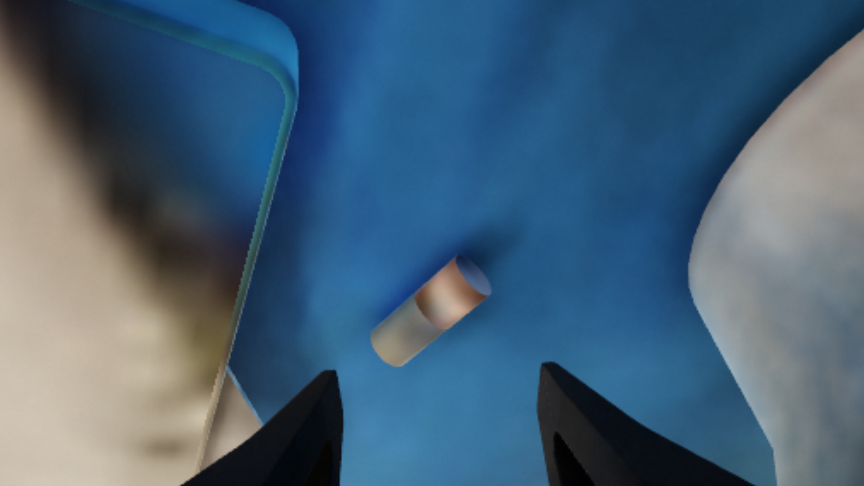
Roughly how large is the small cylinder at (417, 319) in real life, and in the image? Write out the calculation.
True size ≈ 3.8 cm
Edges: (377, 352), (480, 269)
Size in the image = √((480 - 377)² + (352 - 269)²) = 132 px
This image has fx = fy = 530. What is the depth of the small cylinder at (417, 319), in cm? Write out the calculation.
Depth = focal length × true size / size in the image = 530 × 3.8 / 132 = 15.3 cm
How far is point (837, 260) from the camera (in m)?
0.10
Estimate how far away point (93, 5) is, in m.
0.07
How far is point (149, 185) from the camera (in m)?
0.09
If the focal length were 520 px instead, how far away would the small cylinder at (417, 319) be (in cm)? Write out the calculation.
Depth = focal length × true size / size in the image = 520 × 3.8 / 132 = 15.0 cm
